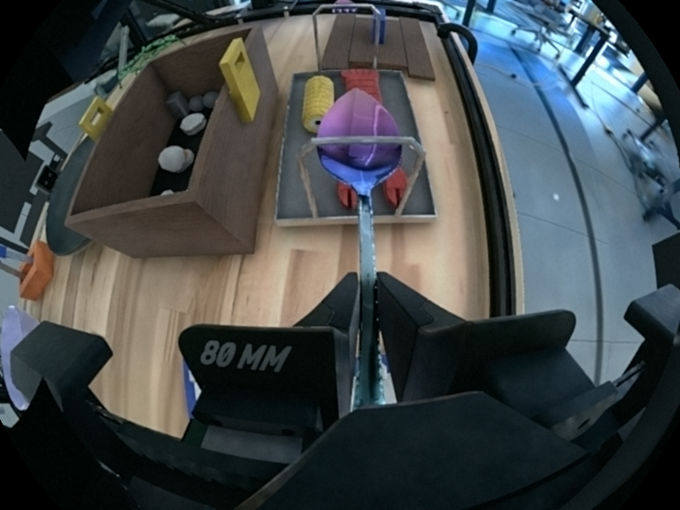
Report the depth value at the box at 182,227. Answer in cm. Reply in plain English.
The depth of the box at 182,227 is 16.4cm.
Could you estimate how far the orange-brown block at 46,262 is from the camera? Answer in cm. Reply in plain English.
The camera sees the orange-brown block at 46,262 at a depth of 22.5cm.
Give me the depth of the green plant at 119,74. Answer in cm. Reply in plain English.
Seen from the camera, the green plant at 119,74 lies at a depth of 32.2cm.
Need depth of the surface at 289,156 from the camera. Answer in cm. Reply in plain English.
The distance between the lens and the surface at 289,156 is 24.1cm.
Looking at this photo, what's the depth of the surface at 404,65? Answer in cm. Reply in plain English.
The surface at 404,65 is at a depth of 29.0cm.
